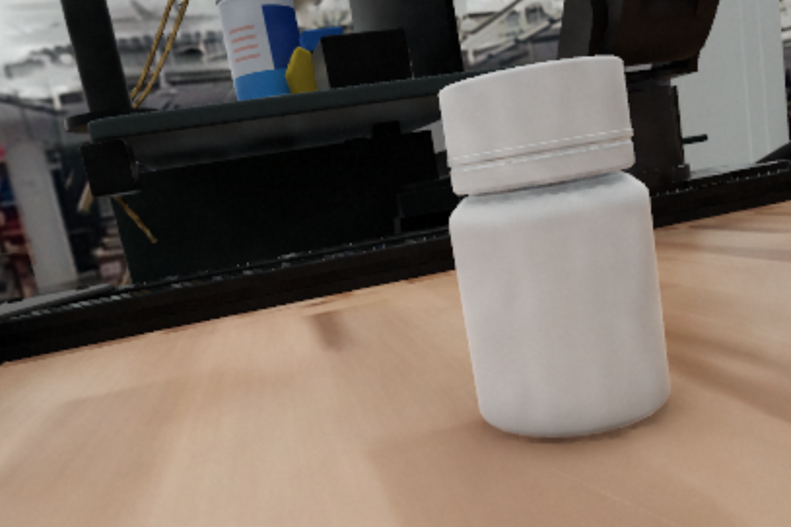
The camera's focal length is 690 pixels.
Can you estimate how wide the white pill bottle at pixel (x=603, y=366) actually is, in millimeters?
around 40 mm
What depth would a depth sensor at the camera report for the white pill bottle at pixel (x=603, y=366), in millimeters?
around 132 mm
